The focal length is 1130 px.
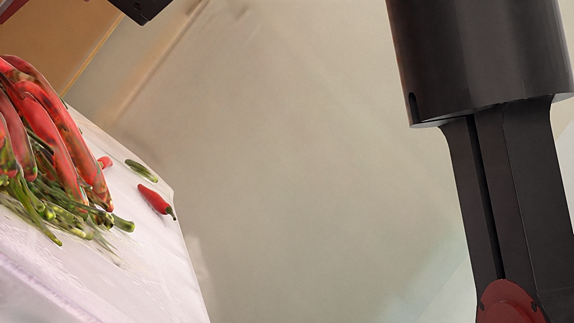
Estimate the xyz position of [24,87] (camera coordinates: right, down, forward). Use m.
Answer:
(-0.136, -0.039, 0.586)

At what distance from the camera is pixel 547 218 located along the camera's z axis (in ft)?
1.237

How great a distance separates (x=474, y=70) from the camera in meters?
0.373

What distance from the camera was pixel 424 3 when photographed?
38.1 centimetres

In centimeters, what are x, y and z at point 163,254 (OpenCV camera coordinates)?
(-7.8, 5.9, 71.4)

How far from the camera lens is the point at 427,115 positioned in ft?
1.263

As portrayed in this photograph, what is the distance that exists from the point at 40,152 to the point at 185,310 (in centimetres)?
11.2

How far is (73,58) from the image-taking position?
3.175 ft

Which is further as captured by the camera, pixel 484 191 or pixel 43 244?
pixel 43 244

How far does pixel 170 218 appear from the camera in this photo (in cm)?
89.2

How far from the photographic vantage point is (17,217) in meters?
0.519

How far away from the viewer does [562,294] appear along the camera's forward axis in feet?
1.229

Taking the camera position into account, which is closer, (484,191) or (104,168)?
(484,191)

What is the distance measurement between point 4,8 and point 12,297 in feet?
0.660

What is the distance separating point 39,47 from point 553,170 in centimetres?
66.2

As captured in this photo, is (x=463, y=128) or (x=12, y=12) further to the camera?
(x=12, y=12)

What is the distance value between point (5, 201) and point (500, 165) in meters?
0.255
